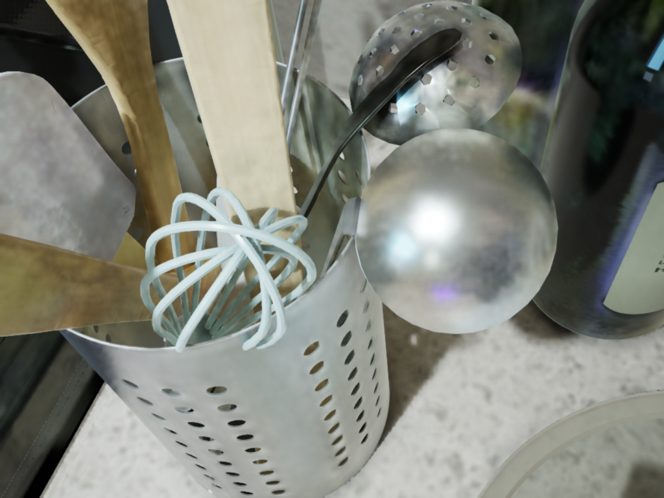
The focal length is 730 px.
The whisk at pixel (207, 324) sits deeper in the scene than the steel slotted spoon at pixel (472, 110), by 4.0cm.
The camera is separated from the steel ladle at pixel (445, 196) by 19.3cm.
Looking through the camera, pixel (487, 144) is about 20.3cm away.
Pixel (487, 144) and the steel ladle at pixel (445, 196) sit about 2.3cm from each other.
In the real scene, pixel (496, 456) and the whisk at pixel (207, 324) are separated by 17.3cm, point to point.
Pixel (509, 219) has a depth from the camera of 19.3cm.
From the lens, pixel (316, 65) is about 48.4cm away.
